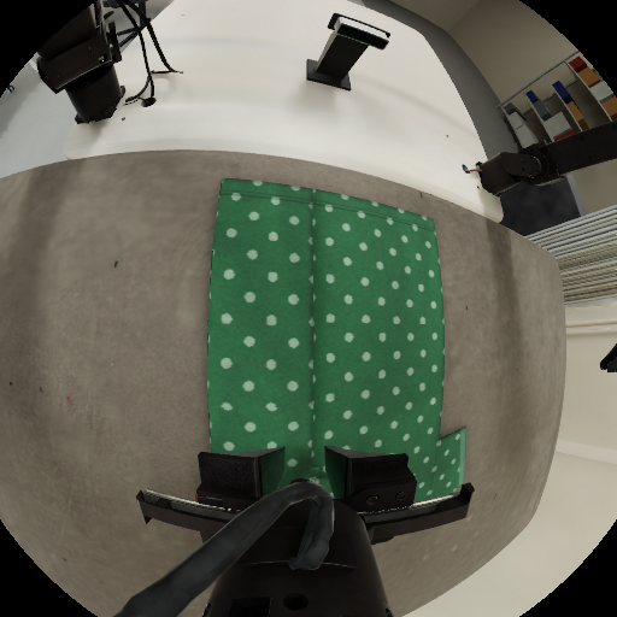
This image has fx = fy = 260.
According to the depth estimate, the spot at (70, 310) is 16 cm from the camera.
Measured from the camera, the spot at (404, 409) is 24 cm away.
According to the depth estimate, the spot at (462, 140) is 34 cm from the camera.
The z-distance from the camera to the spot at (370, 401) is 23 cm.
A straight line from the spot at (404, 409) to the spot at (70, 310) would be 34 cm long.
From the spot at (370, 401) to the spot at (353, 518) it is 16 cm.
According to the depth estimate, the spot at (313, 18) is 28 cm from the camera.
